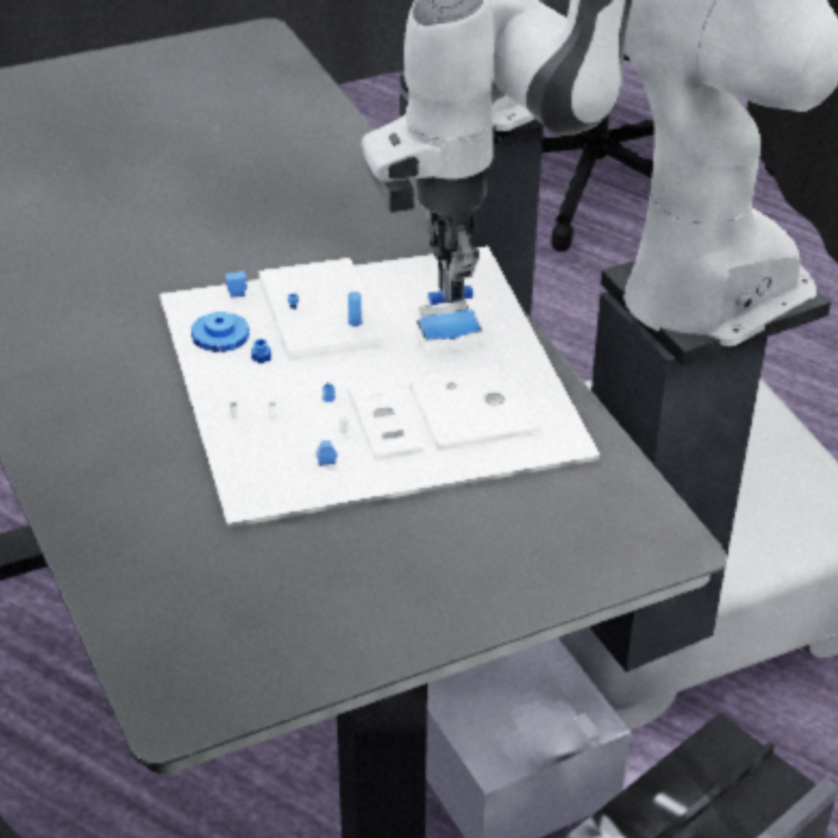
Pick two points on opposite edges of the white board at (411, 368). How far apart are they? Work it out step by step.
True size ≈ 38.3 cm
Endpoints: (193, 409), (541, 345)
Size in pixels = sqrt((541 - 193)^2 + (409 - 345)^2) = 354 px
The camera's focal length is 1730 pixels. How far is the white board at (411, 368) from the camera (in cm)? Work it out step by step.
Depth = focal length * true size / size in pixels = 1730 * 38.3 / 354 = 187.2 cm
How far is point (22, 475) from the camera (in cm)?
171.3
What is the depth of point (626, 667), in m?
2.257
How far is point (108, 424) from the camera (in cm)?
177.6
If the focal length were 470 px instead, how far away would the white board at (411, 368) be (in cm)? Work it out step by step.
Depth = focal length * true size / size in pixels = 470 * 38.3 / 354 = 50.9 cm
